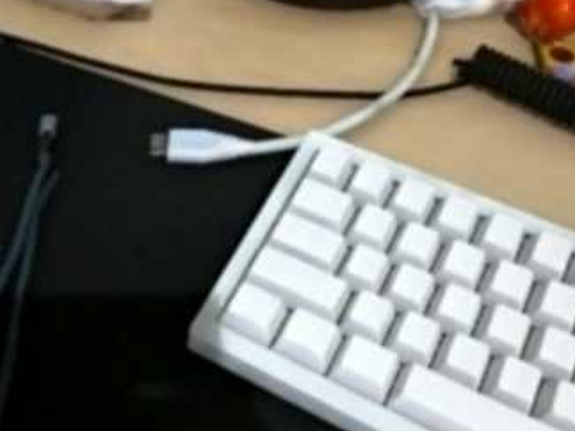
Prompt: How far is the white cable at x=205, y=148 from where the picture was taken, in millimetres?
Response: 349 millimetres

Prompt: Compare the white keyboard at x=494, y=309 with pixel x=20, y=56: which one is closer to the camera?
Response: the white keyboard at x=494, y=309

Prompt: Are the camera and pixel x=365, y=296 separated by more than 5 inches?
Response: yes

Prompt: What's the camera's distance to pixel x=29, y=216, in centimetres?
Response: 31 centimetres

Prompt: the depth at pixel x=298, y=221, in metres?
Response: 0.29 metres

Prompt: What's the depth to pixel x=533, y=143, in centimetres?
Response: 40 centimetres

